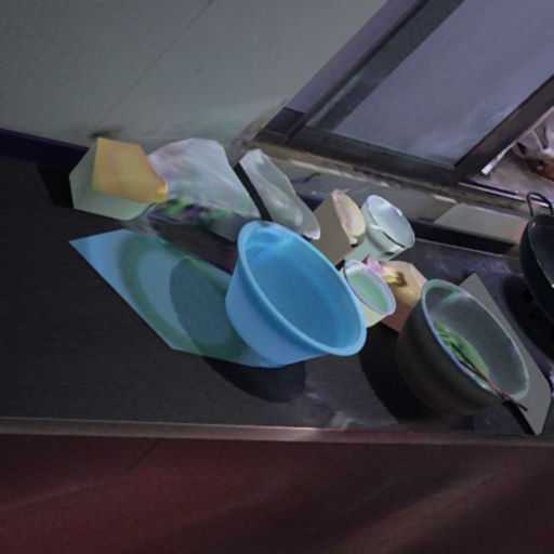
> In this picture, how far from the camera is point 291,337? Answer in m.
2.85
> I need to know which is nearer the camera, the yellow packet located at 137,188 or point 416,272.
yellow packet located at 137,188
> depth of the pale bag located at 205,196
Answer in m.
3.01
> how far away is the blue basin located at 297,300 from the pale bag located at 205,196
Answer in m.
0.25
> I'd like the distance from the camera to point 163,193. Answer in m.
2.93
